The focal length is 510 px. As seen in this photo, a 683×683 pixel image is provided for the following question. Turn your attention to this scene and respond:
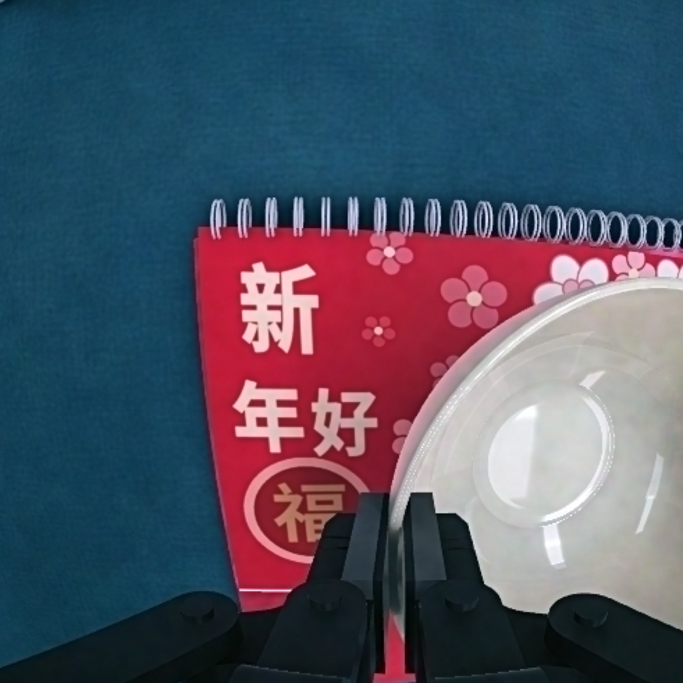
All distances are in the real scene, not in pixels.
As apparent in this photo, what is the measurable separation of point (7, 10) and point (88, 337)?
0.152 meters

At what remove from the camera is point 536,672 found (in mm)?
44

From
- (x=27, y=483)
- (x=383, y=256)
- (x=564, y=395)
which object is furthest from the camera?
(x=27, y=483)

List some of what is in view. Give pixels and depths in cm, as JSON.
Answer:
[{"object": "red desk calendar", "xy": [380, 306], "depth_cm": 17.0}]

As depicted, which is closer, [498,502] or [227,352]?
[498,502]

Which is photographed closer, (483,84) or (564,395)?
(564,395)

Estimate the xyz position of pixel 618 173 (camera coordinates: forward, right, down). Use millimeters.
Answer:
(177, 111, -70)

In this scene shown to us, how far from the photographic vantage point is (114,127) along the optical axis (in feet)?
0.552

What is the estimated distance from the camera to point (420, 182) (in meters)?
0.176

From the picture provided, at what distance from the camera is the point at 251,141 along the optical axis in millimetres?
171

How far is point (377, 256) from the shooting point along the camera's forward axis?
0.549ft

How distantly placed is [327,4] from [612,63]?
120mm

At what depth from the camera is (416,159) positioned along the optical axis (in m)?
0.174

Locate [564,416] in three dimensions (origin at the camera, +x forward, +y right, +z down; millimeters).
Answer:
(148, 70, 24)

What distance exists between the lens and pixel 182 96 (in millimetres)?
168

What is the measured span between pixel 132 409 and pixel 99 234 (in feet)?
0.221

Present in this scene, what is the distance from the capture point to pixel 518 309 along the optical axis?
17.2cm

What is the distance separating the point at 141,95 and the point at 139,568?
19.2 cm
